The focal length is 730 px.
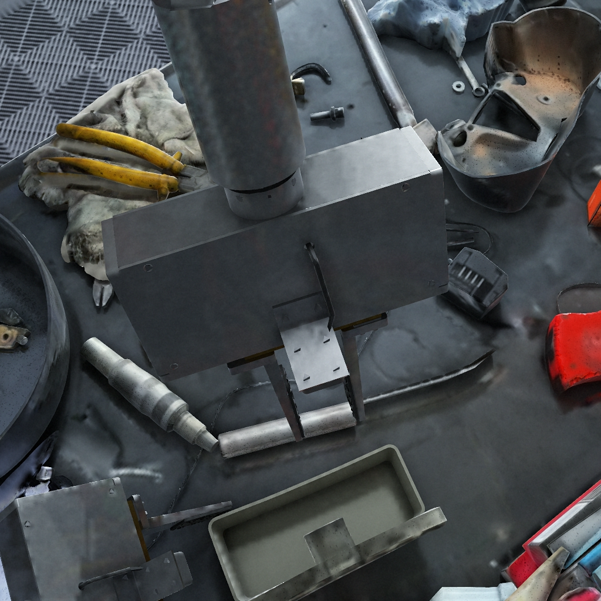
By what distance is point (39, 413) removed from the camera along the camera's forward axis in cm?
62.4

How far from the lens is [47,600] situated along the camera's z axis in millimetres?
478

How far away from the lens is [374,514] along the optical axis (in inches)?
25.02

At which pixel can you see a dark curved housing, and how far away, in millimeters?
(544, 49), 756 millimeters

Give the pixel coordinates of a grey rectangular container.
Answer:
[303,530]

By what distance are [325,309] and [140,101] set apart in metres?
0.470

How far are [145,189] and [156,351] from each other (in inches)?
15.69

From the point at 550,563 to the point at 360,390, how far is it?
0.208 metres

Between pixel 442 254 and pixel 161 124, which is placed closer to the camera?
pixel 442 254

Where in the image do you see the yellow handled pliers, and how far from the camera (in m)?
(203, 179), 0.727 m

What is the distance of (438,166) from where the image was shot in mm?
347

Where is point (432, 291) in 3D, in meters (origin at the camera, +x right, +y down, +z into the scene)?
(0.072, -0.005, 0.399)

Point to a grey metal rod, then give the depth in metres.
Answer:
(235, 442), 0.642 metres

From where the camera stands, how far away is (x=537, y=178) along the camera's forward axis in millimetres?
672

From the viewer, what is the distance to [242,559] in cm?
62.7

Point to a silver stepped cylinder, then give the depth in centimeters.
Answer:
(149, 397), 65.1 centimeters

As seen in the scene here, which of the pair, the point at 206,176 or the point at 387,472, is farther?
the point at 206,176

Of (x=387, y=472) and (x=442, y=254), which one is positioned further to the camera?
(x=387, y=472)

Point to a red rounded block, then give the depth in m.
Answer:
(570,344), 0.648 m

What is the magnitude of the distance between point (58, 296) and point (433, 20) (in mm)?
470

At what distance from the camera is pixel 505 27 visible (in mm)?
728

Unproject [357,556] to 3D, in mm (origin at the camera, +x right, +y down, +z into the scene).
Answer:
(41, 184, 525)

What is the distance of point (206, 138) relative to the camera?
0.313 metres
